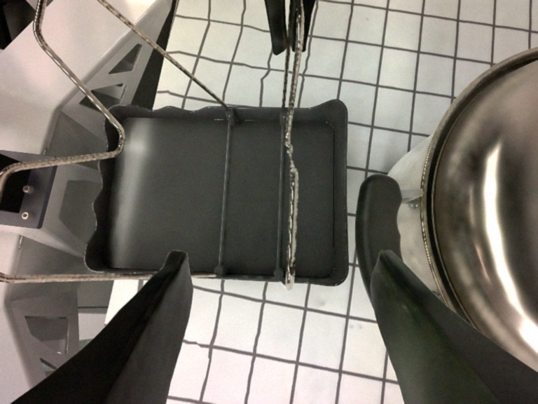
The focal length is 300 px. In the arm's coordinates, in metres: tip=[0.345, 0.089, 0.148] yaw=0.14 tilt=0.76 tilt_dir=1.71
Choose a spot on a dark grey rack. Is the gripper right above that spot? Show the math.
Dark grey rack: at (284, 191)
Going straight down, the gripper lands at: (276, 263)
Error right in the image: about 0.007 m
Error up in the image: about 0.060 m
Image right, in the arm's axes = (cos(yaw), sin(yaw)) = (cos(0.14), sin(0.14)) = (0.990, 0.140)
Image up, in the arm's axes = (-sin(yaw), cos(yaw)) = (-0.140, 0.990)
Move = error right * image right + error up * image up = 0.007 * (0.990, 0.140) + 0.060 * (-0.140, 0.990) = (-0.001, 0.060) m
New position = tip + move = (0.345, 0.089) + (-0.001, 0.060) = (0.344, 0.149) m
Length of the move = sqrt((-0.001)^2 + 0.060^2) = 0.060 m
Lined up (within 0.02 m)? 0.060 >= 0.02, so no
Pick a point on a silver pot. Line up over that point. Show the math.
Silver pot: at (382, 220)
Going straight down, the gripper lands at: (276, 263)
Error right in the image: about 0.048 m
Error up in the image: about 0.021 m
Image right, in the arm's axes = (cos(yaw), sin(yaw)) = (cos(0.14), sin(0.14)) = (0.990, 0.140)
Image up, in the arm's axes = (-sin(yaw), cos(yaw)) = (-0.140, 0.990)
Move = error right * image right + error up * image up = 0.048 * (0.990, 0.140) + 0.021 * (-0.140, 0.990) = (0.045, 0.028) m
New position = tip + move = (0.345, 0.089) + (0.045, 0.028) = (0.390, 0.117) m
Length of the move = sqrt(0.045^2 + 0.028^2) = 0.053 m
Lined up before moving (within 0.02 m)? 0.053 >= 0.02, so no
